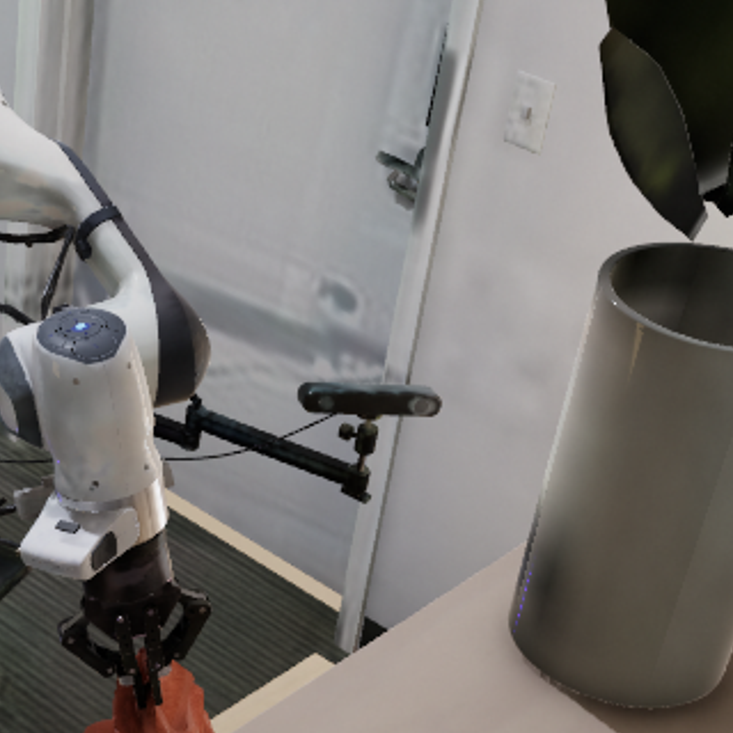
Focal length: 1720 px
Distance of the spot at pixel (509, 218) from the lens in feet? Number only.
9.1
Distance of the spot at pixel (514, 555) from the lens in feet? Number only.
3.0
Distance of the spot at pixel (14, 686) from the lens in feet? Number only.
9.9
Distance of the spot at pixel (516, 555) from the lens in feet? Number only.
3.0
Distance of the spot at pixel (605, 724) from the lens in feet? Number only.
2.6
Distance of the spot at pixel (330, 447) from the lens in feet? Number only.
10.9
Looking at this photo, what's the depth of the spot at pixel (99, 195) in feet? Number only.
4.8
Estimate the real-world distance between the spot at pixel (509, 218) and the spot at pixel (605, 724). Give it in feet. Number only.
6.6
